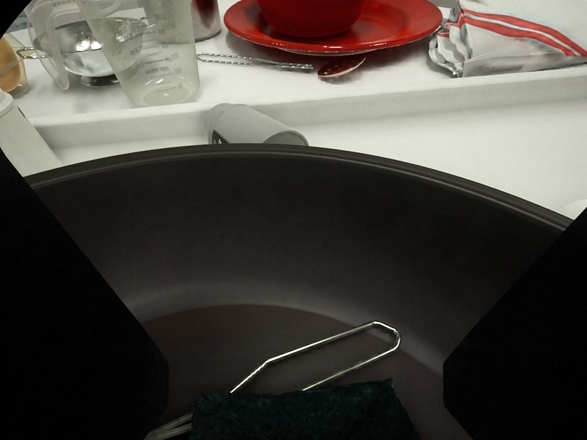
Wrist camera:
Tell me the distance from the camera to the round skimmer near (351, 58). I need it in millimetres. Number only.
337
How far do you reckon the steel ladle near (351, 368) is from the round skimmer near (351, 58), in millimetres? Number only.
308
In terms of distance from the camera, does the steel ladle near (351, 368) exceed point (284, 88)? Write 1 for yes and 0 for no.
0
Identify whichever of point (507, 294) and point (362, 392) lies farther from the camera.
point (362, 392)
Find the real distance, not the image one, between point (362, 392) and point (159, 381). I need it in millimetres. Number only.
57
Between point (507, 294) and point (284, 88), what's the distance, in millimetres? Number only.
290
Tell me by how much point (521, 193) is farther from the camera than point (66, 224). I need it in millimetres. Number only.
64
How far does the camera sit from point (585, 134), in millimetres? Number only.
238
